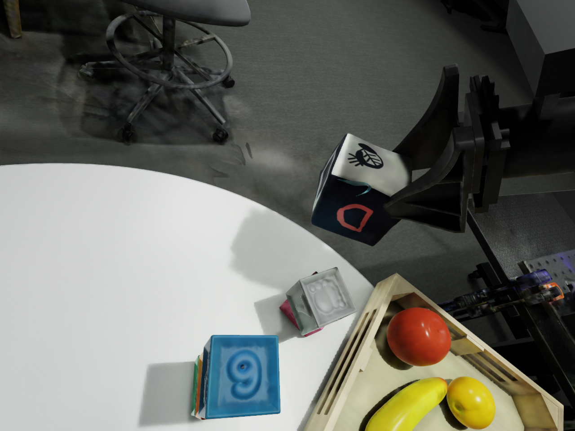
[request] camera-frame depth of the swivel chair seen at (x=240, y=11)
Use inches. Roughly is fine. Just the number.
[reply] 43
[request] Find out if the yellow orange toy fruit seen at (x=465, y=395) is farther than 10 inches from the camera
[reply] Yes
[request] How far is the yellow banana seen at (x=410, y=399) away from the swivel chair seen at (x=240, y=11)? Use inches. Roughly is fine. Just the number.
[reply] 48
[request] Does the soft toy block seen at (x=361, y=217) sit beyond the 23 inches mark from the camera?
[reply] No
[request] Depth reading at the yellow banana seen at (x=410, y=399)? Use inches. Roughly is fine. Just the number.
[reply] 15
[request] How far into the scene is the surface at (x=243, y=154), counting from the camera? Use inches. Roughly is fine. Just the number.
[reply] 60
